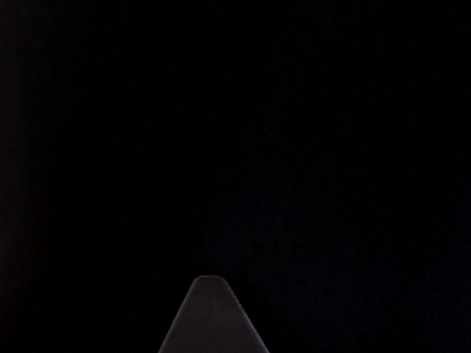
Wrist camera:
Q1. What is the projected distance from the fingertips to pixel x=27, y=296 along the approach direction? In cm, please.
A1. 2.6 cm

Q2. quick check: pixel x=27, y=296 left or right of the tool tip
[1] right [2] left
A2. [2]

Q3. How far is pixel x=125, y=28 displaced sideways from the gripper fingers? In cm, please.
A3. 1.7 cm left

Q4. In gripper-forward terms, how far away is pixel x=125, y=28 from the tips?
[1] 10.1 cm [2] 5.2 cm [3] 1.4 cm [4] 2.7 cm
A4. [2]

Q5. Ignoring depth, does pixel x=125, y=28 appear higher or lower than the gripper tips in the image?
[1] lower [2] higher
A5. [2]

